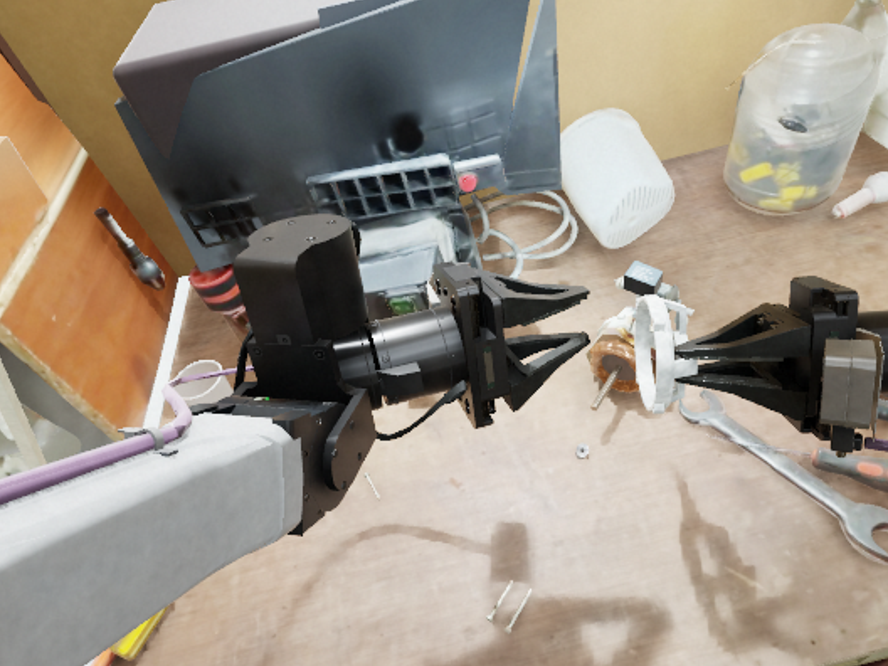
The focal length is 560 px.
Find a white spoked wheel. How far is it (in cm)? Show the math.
Position in the image: (666, 359)
Edges: (663, 299), (668, 405)
Apparent span = sqrt((668 - 663)**2 + (405 - 299)**2) = 106 px
Real span ~ 7.6 cm
Depth = focal length * real span / apparent span = 560 * 7.6 / 106 = 40.2 cm
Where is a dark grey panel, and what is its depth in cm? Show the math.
Position in the image: (258, 108)
Edges: (136, 147), (557, 50)
Apparent span = sqrt((557 - 136)**2 + (147 - 50)**2) = 432 px
Real span ~ 43.0 cm
Depth = focal length * real span / apparent span = 560 * 43.0 / 432 = 55.7 cm
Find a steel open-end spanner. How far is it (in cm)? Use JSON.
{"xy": [851, 520], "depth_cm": 50.6}
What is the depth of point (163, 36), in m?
0.554
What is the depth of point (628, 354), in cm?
58.9
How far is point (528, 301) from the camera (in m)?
0.353
